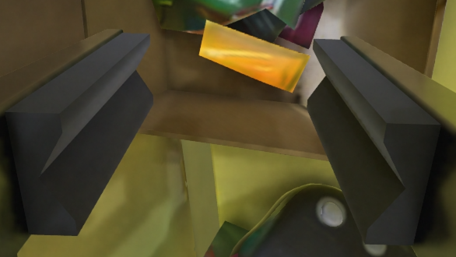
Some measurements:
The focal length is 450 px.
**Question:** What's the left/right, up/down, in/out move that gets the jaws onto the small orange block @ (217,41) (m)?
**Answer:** left: 0.006, up: 0.002, forward: 0.037

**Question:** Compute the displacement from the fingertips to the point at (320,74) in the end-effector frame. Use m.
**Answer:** right: 0.034, down: 0.012, forward: 0.044

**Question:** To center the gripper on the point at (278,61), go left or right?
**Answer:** right

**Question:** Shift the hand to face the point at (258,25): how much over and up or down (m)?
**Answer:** right: 0.009, up: 0.007

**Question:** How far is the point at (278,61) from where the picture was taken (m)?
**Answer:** 0.161

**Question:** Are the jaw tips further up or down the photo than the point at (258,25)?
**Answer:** down

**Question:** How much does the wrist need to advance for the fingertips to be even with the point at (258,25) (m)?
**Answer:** 0.041

